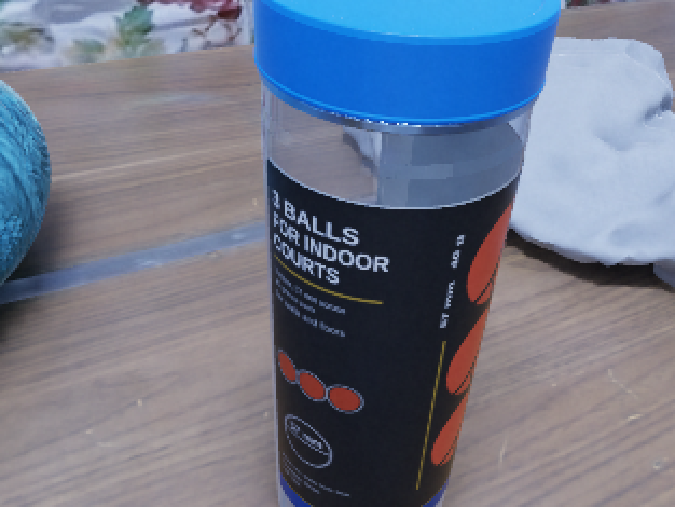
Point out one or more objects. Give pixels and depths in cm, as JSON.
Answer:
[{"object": "bottle", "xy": [410, 231], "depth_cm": 14.2}]

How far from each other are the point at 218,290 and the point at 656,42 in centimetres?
54.1

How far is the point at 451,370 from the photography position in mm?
176

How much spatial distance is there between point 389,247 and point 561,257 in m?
0.259

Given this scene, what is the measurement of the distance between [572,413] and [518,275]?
9.5 centimetres

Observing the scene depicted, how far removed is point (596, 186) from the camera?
14.28 inches

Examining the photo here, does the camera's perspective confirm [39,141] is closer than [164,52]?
Yes

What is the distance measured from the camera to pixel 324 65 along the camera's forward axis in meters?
0.125

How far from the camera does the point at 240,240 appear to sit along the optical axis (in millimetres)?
378

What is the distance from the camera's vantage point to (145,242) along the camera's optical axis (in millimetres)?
374

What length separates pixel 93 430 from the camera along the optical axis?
0.897 feet

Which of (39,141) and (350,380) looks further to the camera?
(39,141)

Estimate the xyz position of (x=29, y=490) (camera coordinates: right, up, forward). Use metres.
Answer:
(-0.113, -0.087, 0.251)

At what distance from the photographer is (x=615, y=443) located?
274 mm

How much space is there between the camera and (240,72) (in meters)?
0.560

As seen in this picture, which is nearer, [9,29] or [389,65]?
[389,65]

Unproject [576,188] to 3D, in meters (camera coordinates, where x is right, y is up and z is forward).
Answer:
(0.131, 0.035, 0.365)

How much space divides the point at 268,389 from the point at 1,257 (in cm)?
12.4
